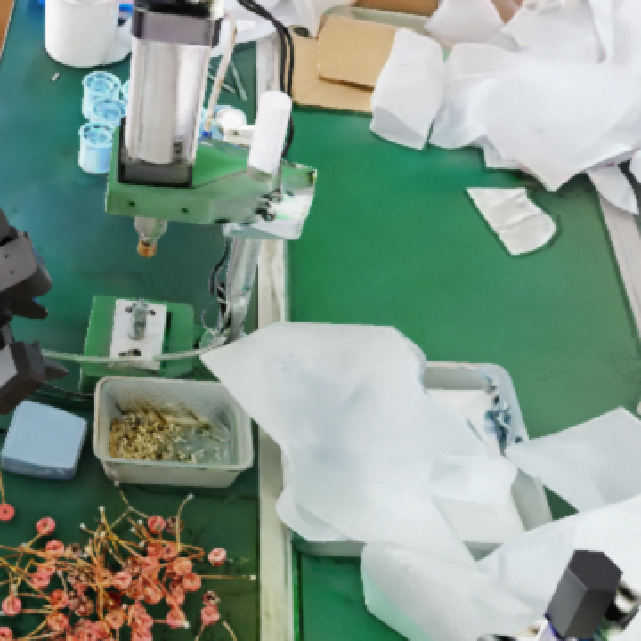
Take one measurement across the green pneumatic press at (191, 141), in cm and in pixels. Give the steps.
Physical size ≈ 17.7 cm
Edges: (114, 130), (280, 154)
Size in pixels = √((280 − 114)² + (154 − 130)²) = 168 px
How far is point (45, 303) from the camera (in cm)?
139.0
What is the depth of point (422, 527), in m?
1.118
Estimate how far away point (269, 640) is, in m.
1.130
